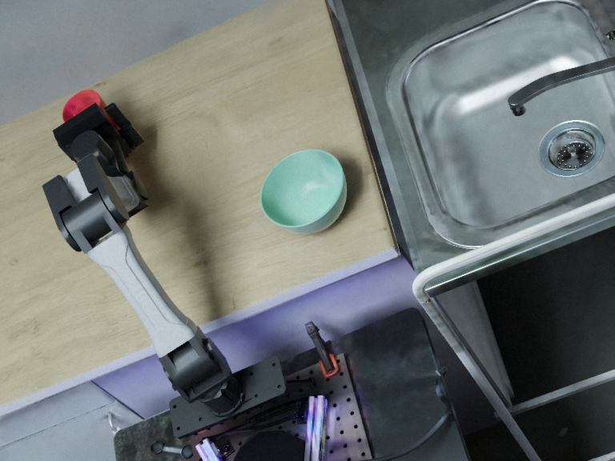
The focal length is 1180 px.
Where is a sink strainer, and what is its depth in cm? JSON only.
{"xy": [575, 155], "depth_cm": 205.2}
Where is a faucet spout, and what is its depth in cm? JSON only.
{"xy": [515, 106], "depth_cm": 178.1}
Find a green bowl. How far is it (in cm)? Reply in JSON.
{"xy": [308, 196], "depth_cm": 200.6}
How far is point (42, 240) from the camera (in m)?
2.215
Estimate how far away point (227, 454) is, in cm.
200.0
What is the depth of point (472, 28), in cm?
205.8
